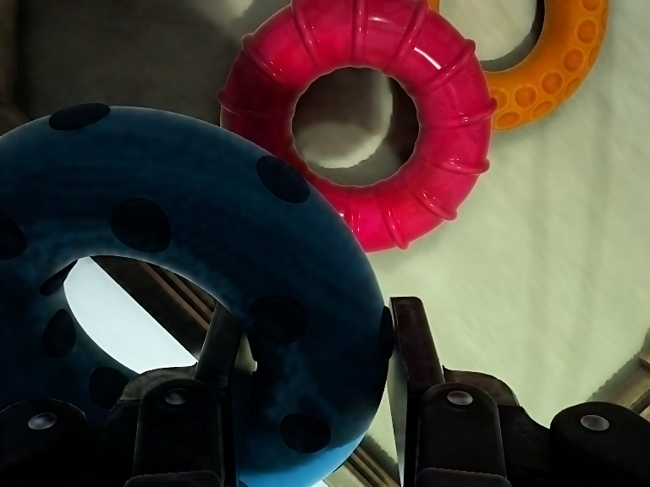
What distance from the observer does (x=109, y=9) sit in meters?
0.25

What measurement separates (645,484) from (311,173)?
177 millimetres

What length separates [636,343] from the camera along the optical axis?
0.31 meters

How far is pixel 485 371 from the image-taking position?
0.30m

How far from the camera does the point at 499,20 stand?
275mm

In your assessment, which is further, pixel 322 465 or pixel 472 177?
pixel 472 177

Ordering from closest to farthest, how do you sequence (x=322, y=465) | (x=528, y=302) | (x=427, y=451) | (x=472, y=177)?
(x=427, y=451)
(x=322, y=465)
(x=472, y=177)
(x=528, y=302)

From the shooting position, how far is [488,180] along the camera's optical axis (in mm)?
286

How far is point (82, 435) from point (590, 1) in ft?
0.77

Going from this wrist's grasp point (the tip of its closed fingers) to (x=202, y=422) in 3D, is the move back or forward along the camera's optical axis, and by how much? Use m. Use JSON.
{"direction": "back", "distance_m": 0.051}

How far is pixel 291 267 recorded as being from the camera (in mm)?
118

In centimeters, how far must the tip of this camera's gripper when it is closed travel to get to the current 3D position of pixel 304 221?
3.9

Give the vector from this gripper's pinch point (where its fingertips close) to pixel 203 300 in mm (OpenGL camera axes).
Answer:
(-44, -4, -110)

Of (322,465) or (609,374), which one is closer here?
(322,465)

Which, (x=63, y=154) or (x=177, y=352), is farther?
(x=177, y=352)

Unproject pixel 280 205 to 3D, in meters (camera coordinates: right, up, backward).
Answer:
(-0.007, 0.006, -0.118)

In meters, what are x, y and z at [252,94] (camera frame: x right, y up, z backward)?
(-0.023, 0.048, -0.229)

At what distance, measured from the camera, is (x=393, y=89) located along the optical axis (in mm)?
272

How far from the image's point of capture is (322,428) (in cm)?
13.3

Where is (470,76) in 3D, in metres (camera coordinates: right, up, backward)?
(0.046, 0.053, -0.226)

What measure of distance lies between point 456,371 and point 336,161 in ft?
0.52

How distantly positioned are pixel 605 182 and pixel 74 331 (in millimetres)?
226

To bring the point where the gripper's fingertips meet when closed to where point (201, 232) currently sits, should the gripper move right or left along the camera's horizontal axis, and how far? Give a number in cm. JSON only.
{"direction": "left", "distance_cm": 1.9}

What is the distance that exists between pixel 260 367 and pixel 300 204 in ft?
0.12

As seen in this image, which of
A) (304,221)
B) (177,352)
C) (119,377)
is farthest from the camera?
(177,352)

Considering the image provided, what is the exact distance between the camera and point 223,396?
0.12m
